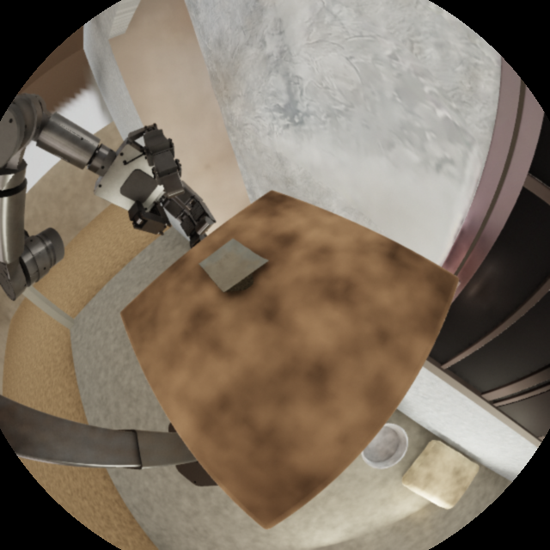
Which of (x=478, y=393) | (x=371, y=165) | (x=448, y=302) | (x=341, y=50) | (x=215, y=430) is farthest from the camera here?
(x=478, y=393)

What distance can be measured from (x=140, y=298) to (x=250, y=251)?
149 millimetres

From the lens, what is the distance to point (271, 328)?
0.18 m

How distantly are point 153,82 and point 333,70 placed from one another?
4.850ft

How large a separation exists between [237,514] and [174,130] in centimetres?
281.0

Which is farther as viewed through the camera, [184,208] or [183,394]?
[184,208]

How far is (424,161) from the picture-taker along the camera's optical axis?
25.4 cm

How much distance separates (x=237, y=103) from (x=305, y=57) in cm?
25.4

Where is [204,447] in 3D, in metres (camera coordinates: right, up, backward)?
(-0.054, -0.132, -0.124)

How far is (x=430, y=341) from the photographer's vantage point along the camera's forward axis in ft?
0.46

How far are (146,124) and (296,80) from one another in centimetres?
136.1

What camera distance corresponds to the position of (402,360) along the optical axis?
0.14 meters

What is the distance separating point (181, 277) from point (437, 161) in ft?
1.31

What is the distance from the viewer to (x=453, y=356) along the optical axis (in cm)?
46.8

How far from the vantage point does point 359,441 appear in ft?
0.36

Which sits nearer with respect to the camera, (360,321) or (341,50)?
(360,321)

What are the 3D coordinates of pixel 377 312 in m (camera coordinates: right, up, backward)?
(0.086, -0.031, -0.166)

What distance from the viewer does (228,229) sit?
273mm

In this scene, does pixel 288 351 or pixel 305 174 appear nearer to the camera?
pixel 288 351

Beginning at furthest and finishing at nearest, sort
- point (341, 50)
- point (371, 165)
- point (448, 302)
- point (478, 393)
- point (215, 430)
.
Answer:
point (478, 393) → point (371, 165) → point (341, 50) → point (448, 302) → point (215, 430)

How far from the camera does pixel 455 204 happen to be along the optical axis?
10.12 inches

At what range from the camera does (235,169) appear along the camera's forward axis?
178.2cm

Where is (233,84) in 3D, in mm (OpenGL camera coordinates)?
(-105, 478, -391)
